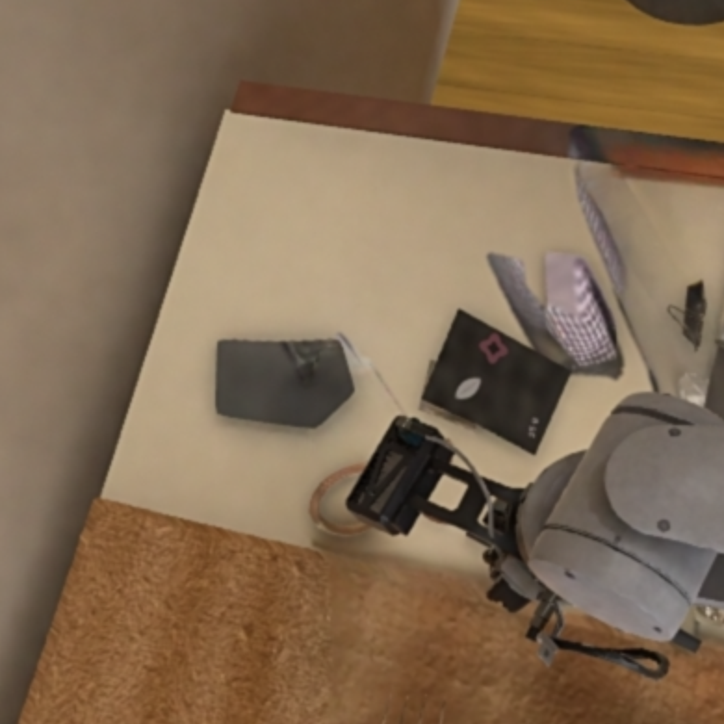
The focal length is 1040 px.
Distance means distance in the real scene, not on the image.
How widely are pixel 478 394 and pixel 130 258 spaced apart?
1.034 ft

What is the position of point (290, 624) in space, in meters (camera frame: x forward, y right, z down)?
(0.735, -0.051, 0.188)

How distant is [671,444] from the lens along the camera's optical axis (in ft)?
1.45

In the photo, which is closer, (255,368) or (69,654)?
(69,654)

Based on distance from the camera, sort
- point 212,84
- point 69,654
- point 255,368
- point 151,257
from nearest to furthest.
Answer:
point 69,654, point 255,368, point 151,257, point 212,84

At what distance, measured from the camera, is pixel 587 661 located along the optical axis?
2.253 ft

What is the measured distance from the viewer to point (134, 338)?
0.91 m

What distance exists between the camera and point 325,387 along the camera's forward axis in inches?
31.44

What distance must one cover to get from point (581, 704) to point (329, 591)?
19.3cm

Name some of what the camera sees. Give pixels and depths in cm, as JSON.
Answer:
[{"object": "dark grey slab", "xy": [264, 372], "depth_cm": 81.2}]

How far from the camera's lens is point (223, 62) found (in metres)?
0.99

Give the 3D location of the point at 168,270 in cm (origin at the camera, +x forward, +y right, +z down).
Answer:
(95.0, -17.3, -8.1)

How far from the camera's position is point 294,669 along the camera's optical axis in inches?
28.45

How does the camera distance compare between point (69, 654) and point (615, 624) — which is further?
point (69, 654)

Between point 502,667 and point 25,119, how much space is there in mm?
487

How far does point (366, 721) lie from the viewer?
2.298 ft

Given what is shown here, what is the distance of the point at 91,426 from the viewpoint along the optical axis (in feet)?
2.83

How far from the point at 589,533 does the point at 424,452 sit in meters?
0.18
